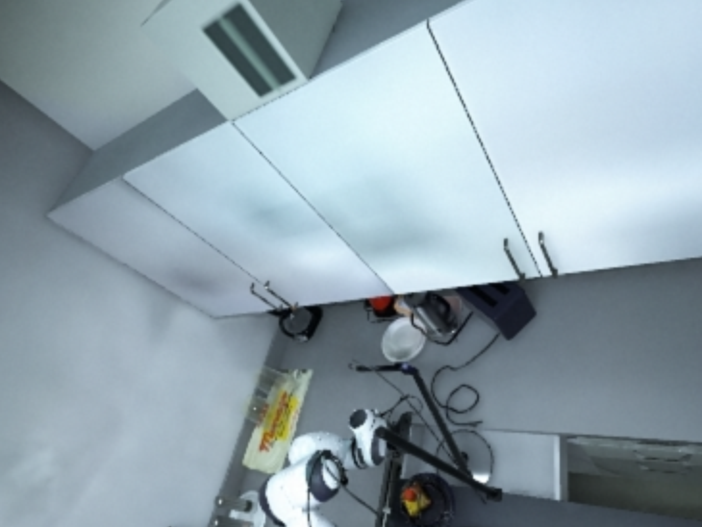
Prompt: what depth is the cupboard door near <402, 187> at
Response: Approximately 1.02 meters.

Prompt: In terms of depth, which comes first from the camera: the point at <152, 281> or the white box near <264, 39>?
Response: The white box near <264, 39>.

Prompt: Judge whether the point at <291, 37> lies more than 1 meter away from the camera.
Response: No.

